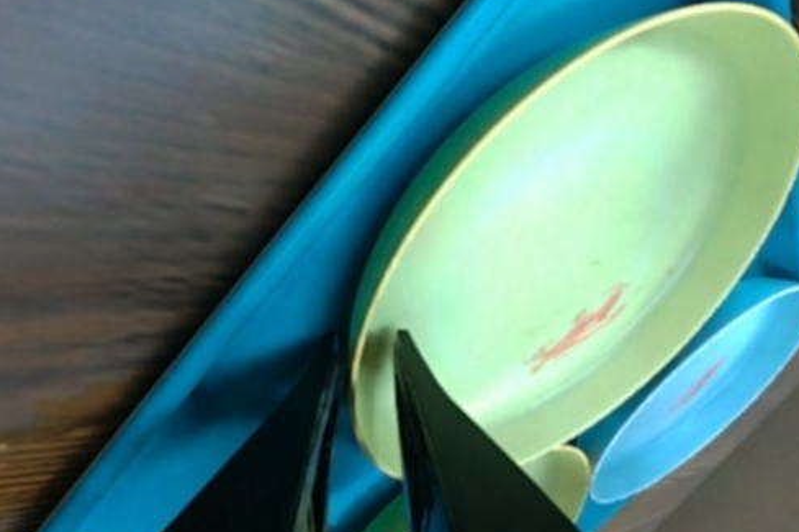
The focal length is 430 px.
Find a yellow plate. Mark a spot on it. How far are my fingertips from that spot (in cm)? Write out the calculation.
Where the fingertips would meet: at (368, 341), depth ≈ 13.5 cm
Yellow plate: at (714, 105), depth ≈ 15.1 cm
Ahead = object depth − fingertip depth = 15.1 − 13.5 = 1.6 cm
Right of the fingertips ≈ 12.1 cm
Down from the fingertips ≈ -7.7 cm
Straight-line distance = √(ahead² + right² + down²) = √(1.6² + 12.1² + (-7.7)²) = 14.4 cm
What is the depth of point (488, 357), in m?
0.17
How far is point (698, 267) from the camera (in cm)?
19.6
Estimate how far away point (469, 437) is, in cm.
8.2
